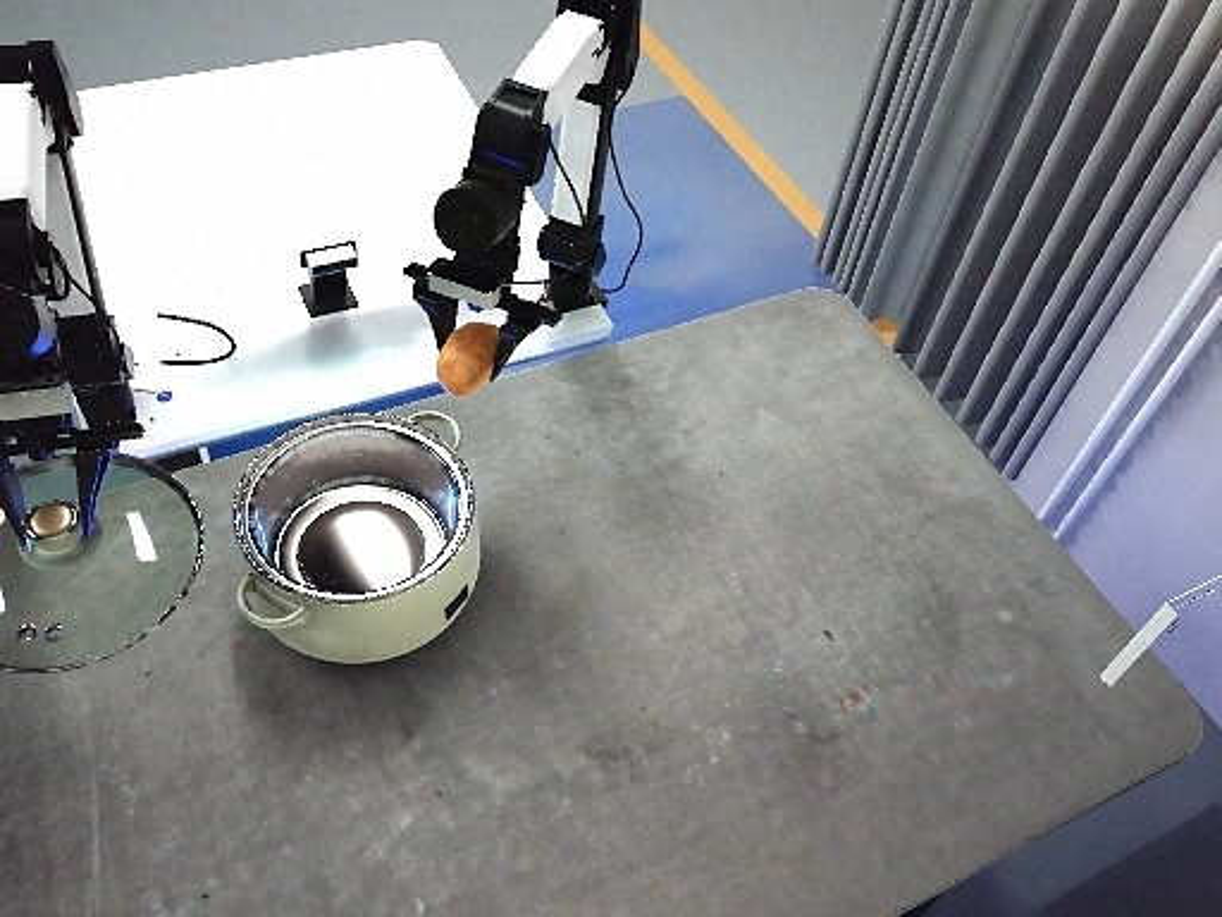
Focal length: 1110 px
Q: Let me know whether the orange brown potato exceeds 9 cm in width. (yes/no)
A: No.
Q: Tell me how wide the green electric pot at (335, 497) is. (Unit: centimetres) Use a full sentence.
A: The width of the green electric pot at (335, 497) is 23.4 cm.
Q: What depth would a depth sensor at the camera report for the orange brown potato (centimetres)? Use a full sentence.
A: The orange brown potato lies at roughly 112.1 cm from the camera.
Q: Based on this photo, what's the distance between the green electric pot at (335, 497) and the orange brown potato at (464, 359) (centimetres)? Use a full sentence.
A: distance from the green electric pot at (335, 497) to the orange brown potato at (464, 359) is roughly 23.5 cm
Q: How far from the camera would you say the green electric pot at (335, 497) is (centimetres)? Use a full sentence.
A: Seen from the camera, the green electric pot at (335, 497) lies at a depth of 122.4 cm.
